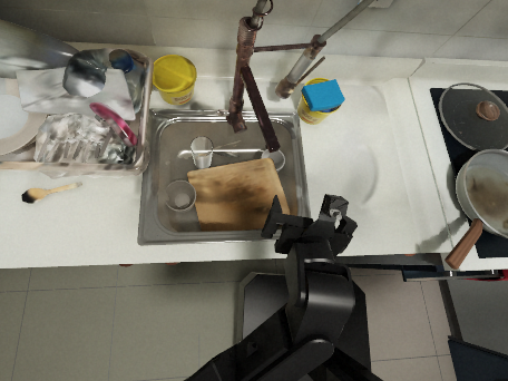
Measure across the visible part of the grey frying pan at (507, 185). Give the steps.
Physical span ≈ 22.2 cm
Edge pixels: (471, 158), (501, 237)
Apparent span = √((501 − 471)² + (237 − 158)²) = 85 px
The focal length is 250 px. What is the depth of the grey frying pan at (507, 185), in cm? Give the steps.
Distance from the camera = focal length × physical span / apparent span = 250 × 22.2 / 85 = 65.3 cm
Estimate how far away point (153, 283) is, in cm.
139.0
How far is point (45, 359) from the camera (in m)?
1.246
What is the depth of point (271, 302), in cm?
118.4
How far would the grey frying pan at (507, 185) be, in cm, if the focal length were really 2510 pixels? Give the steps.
Distance from the camera = focal length × physical span / apparent span = 2510 × 22.2 / 85 = 655.6 cm
